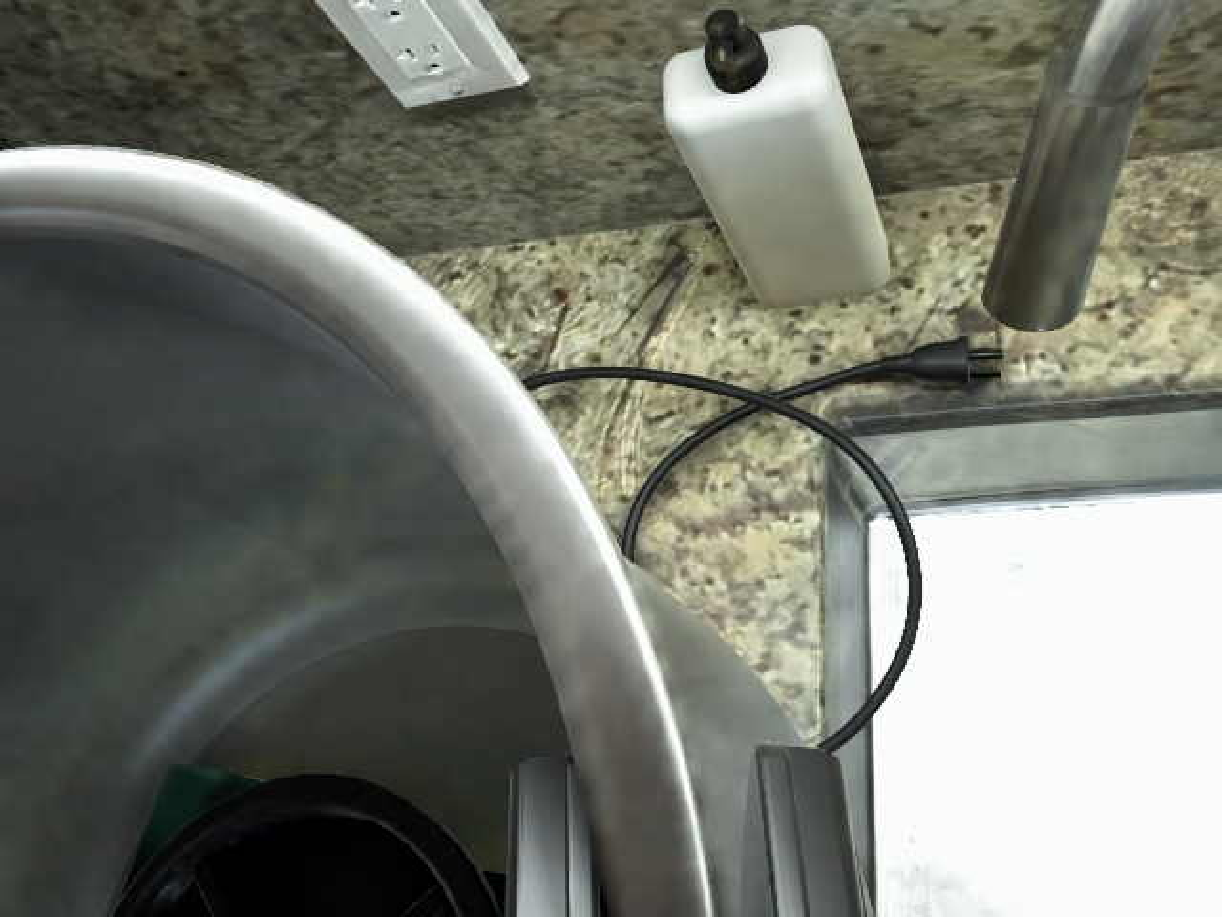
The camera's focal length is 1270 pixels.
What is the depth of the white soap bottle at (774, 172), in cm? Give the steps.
Real size ≈ 7.4 cm
Edges: (702, 194), (858, 148)
Size in pixels = √((858 − 702)² + (194 − 148)²) = 163 px
Depth = focal length × real size ÷ size in pixels = 1270 × 7.4 ÷ 163 = 57.7 cm
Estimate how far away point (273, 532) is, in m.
0.245
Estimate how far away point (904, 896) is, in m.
0.711
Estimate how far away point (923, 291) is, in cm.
67.1
